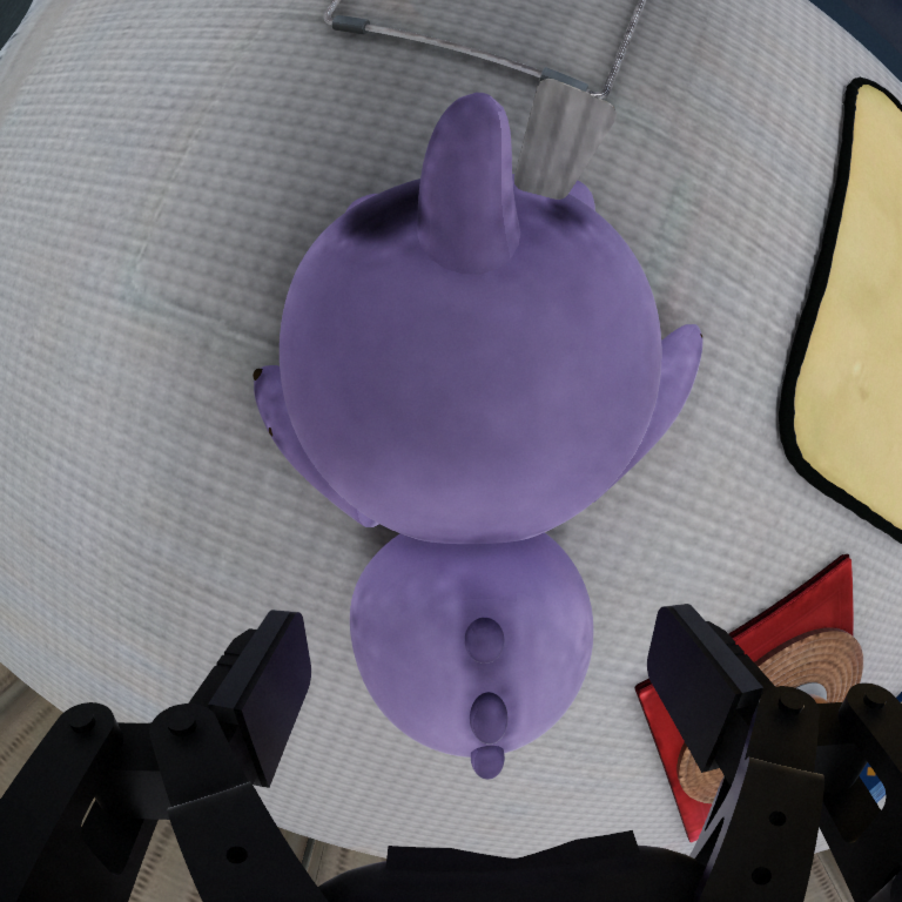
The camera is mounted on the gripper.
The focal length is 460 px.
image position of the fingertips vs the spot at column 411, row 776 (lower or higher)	higher
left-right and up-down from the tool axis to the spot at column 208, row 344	left 0.118 meters, up 0.076 meters
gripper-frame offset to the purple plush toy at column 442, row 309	left 0.010 meters, up 0.077 meters, forward 0.010 meters
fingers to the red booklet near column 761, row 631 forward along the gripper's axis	0.085 meters
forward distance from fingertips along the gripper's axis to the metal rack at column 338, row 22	0.092 meters
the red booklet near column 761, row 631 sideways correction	right 0.167 meters
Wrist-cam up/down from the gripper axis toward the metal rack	up
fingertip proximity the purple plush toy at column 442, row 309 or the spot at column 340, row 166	the purple plush toy
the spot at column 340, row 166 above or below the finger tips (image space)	above
